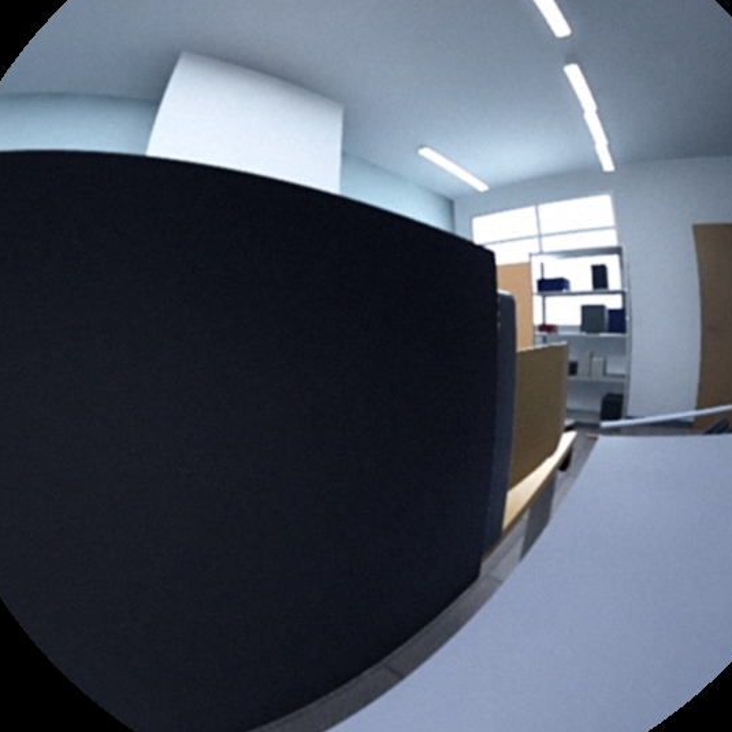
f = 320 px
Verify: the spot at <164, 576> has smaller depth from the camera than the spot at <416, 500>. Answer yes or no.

yes

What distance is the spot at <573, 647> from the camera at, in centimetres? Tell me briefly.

The spot at <573, 647> sits 15.7 cm from the camera.

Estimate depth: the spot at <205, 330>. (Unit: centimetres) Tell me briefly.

From where the picture was taken, the spot at <205, 330> is about 10.6 cm away.

